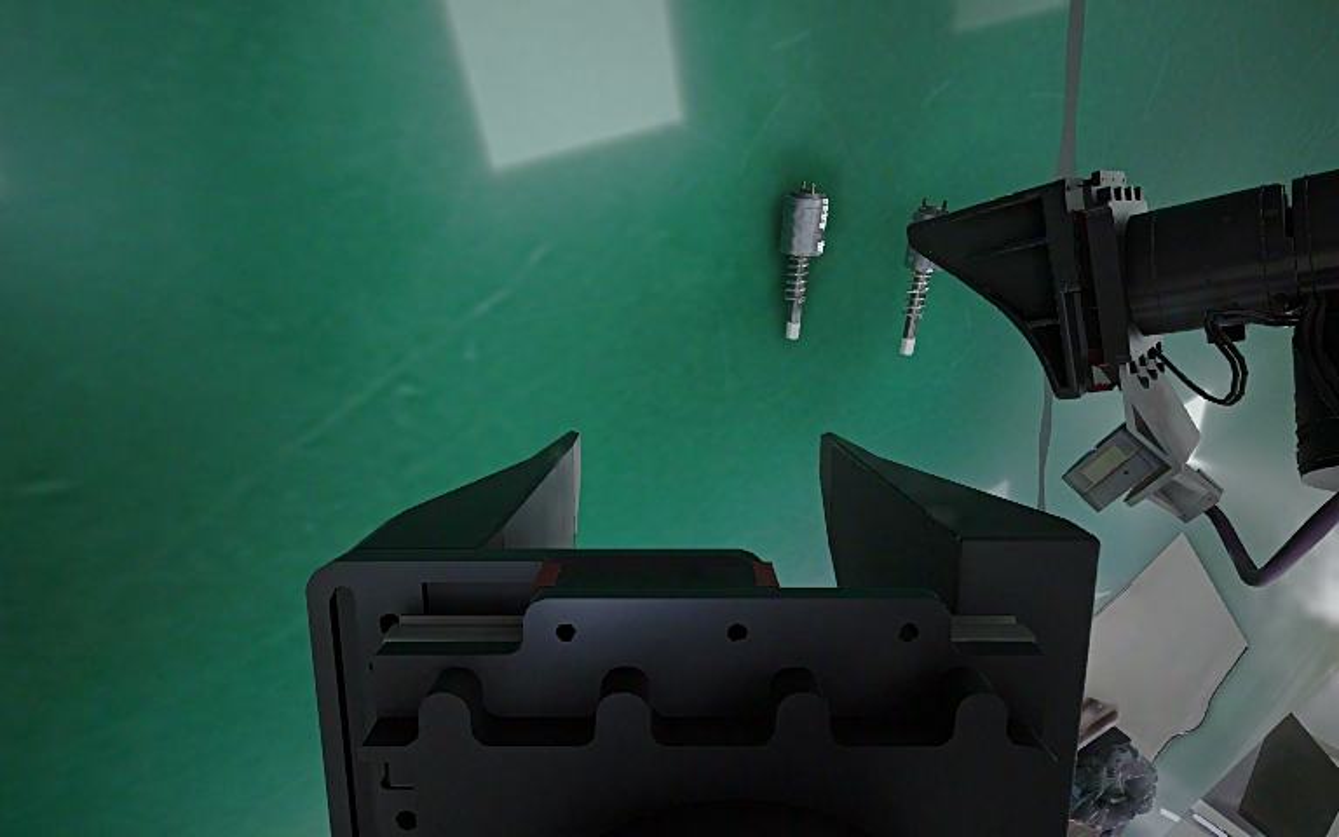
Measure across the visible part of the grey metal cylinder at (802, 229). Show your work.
Real span: about 3.7 cm
Endpoints: (800, 257), (807, 188)
Span in pixels = sqrt((807 - 800)^2 + (257 - 188)^2) = 69 px
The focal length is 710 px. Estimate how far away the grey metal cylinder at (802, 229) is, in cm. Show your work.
Distance from the camera = focal length * real span / span in pixels = 710 * 3.7 / 69 = 38.1 cm
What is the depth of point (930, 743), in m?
0.08
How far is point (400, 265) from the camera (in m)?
0.31
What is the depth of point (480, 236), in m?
0.32
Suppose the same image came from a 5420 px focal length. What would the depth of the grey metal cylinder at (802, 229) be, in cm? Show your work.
Distance from the camera = focal length * real span / span in pixels = 5420 * 3.7 / 69 = 290.6 cm
